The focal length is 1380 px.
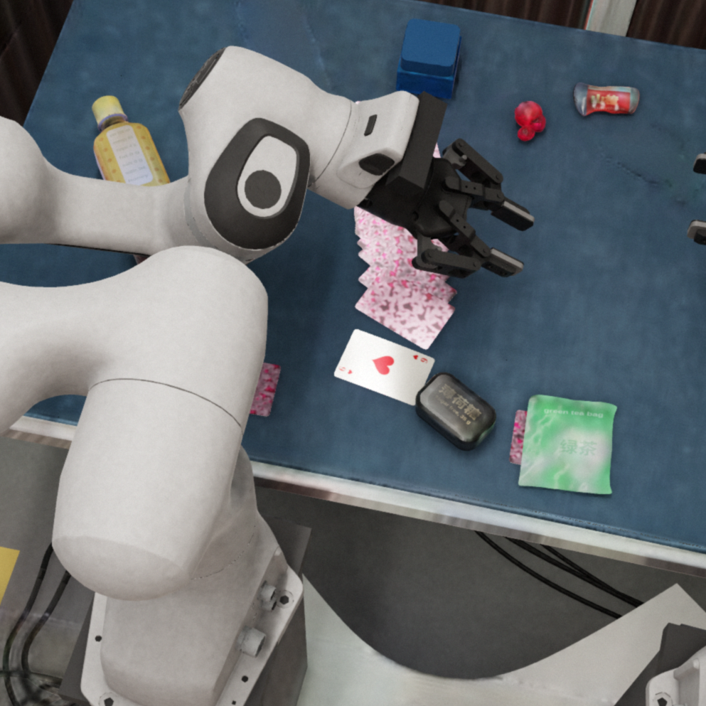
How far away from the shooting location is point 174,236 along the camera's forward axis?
4.023 ft

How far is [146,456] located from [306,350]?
0.499m

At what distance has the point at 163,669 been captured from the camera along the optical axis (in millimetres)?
1134

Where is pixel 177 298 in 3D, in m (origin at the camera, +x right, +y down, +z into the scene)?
(-0.119, -0.037, 0.930)

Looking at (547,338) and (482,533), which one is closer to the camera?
(547,338)

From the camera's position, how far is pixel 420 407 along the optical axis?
4.307 ft

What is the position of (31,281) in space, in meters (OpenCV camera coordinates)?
(-0.326, -0.073, 1.396)

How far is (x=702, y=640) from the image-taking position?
3.997 feet

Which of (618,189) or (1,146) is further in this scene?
(618,189)

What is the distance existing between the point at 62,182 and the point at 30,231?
0.079 metres

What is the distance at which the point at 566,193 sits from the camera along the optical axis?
4.772ft

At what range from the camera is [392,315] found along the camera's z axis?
4.537 feet

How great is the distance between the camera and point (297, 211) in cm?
117.1

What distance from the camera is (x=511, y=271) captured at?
1.287 metres

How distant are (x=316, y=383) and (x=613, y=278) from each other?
1.067ft

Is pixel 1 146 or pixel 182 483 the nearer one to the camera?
pixel 182 483

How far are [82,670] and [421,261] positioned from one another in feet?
1.537

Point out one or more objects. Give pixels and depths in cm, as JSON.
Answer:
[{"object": "green packet", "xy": [582, 432], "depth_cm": 132.3}, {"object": "blue block", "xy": [434, 71], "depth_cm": 147.2}, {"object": "playing card", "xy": [377, 370], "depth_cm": 135.5}, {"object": "red wrapped snack", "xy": [591, 97], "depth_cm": 150.0}, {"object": "black tin", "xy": [447, 393], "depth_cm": 131.8}]
